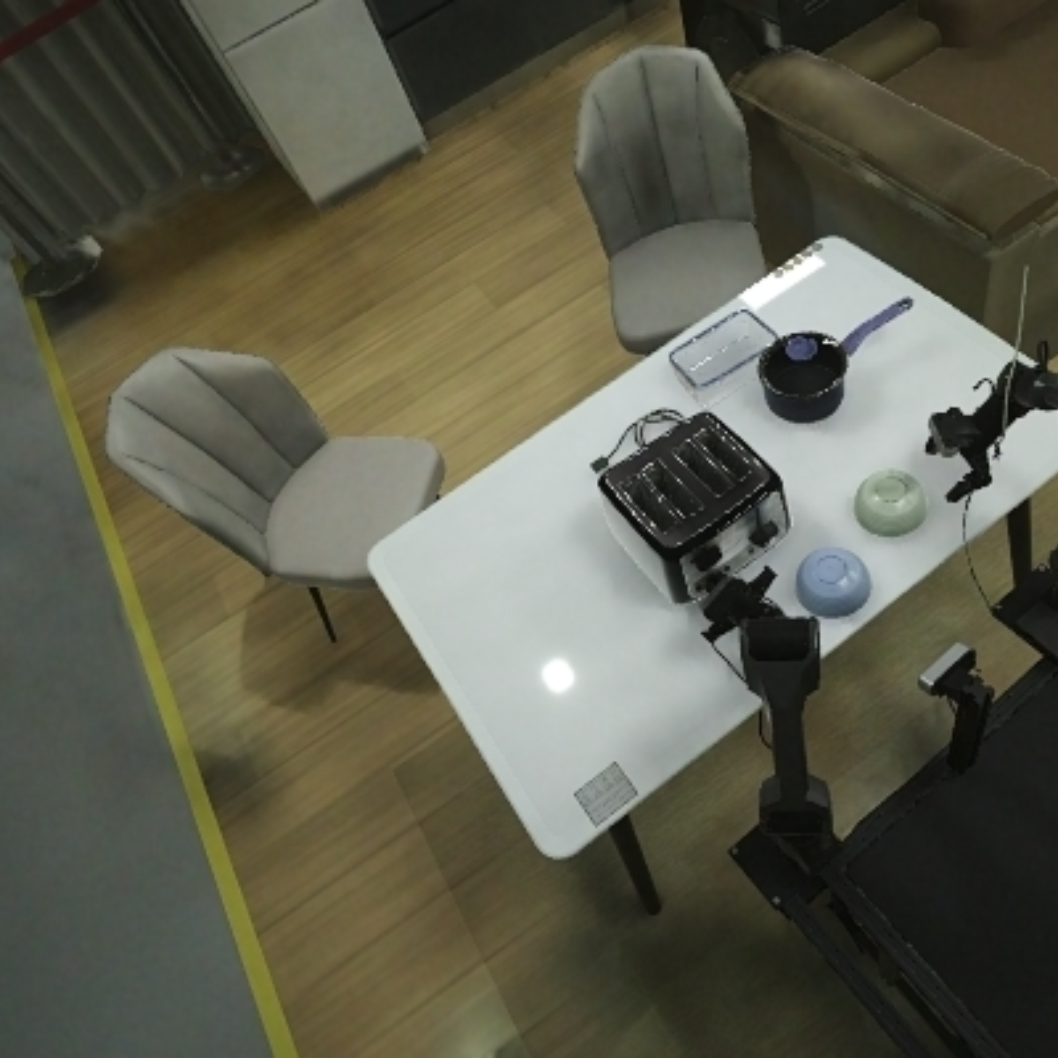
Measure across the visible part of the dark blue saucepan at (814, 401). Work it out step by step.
Real size: about 14.4 cm
Opposite edges: (765, 400), (841, 402)
Apparent size = sqrt((841 - 765)^2 + (402 - 400)^2) = 76 px
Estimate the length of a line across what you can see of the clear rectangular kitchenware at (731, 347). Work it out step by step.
Real size: about 21.2 cm
Opposite edges: (678, 380), (767, 325)
Apparent size = sqrt((767 - 678)^2 + (380 - 325)^2) = 105 px
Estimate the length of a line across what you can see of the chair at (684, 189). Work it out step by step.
Real size: about 43.6 cm
Opposite edges: (592, 214), (750, 172)
Apparent size = sqrt((750 - 592)^2 + (214 - 172)^2) = 163 px
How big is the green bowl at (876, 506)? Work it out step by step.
Real size: about 12.9 cm
Opposite edges: (851, 502), (928, 502)
Apparent size = 928 - 851 = 77 px
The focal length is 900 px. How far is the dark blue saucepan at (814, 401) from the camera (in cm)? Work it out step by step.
Depth = focal length * real size / apparent size = 900 * 14.4 / 76 = 170.5 cm
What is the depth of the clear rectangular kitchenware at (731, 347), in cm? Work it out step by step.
Depth = focal length * real size / apparent size = 900 * 21.2 / 105 = 181.7 cm
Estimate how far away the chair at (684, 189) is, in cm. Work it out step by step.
Depth = focal length * real size / apparent size = 900 * 43.6 / 163 = 240.7 cm
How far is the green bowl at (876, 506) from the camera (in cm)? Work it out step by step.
Depth = focal length * real size / apparent size = 900 * 12.9 / 77 = 150.8 cm
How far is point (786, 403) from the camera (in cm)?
171.2
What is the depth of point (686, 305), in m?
2.395
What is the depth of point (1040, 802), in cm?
135.5
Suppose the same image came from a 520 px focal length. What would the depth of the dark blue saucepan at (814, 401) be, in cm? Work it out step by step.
Depth = focal length * real size / apparent size = 520 * 14.4 / 76 = 98.5 cm
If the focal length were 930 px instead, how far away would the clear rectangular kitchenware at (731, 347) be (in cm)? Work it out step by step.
Depth = focal length * real size / apparent size = 930 * 21.2 / 105 = 187.8 cm
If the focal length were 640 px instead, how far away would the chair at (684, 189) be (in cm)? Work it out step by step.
Depth = focal length * real size / apparent size = 640 * 43.6 / 163 = 171.2 cm
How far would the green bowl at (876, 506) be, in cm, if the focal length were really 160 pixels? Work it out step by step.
Depth = focal length * real size / apparent size = 160 * 12.9 / 77 = 26.8 cm
